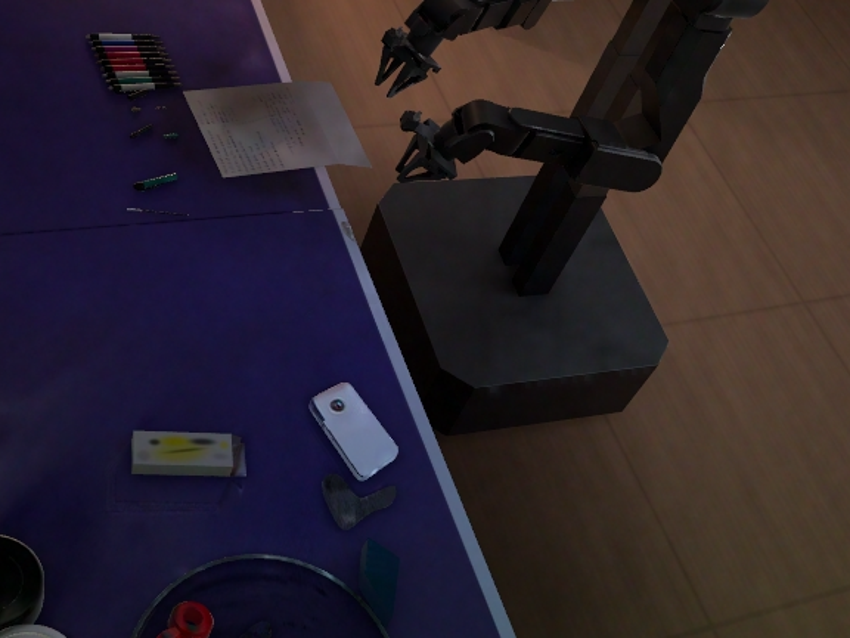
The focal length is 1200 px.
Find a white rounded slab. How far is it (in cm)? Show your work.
Position in the image: (329, 405)
Edges: (325, 391), (380, 467)
Span in the image = sqrt((380 - 325)**2 + (467 - 391)**2) = 94 px
Physical span ~ 15.1 cm
Depth = focal length * physical span / span in the image = 1200 * 15.1 / 94 = 192.8 cm
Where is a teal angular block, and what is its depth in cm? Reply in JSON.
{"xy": [375, 556], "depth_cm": 170.5}
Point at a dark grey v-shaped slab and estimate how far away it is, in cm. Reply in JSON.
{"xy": [354, 511], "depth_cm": 177.6}
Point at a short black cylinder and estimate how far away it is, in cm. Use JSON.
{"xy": [0, 585], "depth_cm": 154.1}
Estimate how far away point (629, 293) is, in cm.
293.8
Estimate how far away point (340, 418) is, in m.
1.857
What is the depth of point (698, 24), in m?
1.943
